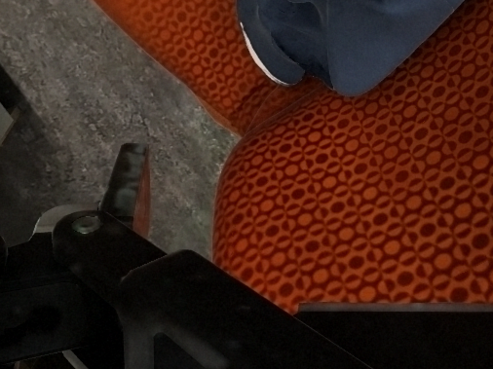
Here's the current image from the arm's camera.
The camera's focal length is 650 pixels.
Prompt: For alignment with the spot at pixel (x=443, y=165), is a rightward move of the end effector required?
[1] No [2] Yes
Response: 2

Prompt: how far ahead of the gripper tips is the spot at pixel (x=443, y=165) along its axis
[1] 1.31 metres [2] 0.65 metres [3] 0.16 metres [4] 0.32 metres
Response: 4

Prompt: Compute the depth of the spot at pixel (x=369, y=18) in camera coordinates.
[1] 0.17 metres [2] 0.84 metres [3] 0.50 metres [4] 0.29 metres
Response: 3

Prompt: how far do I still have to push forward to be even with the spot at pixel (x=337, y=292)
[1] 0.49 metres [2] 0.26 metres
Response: 2

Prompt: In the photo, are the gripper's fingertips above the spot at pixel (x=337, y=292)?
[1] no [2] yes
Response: 2

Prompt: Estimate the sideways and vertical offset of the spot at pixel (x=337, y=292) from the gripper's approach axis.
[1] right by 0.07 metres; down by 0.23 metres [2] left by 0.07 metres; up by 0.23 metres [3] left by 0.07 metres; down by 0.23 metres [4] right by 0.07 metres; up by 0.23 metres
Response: 1

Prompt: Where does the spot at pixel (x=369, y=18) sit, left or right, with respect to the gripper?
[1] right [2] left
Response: 1

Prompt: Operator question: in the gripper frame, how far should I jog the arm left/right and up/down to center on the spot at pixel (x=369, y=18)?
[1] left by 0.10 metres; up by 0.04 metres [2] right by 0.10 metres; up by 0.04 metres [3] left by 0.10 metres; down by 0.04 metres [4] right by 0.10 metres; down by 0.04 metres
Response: 4

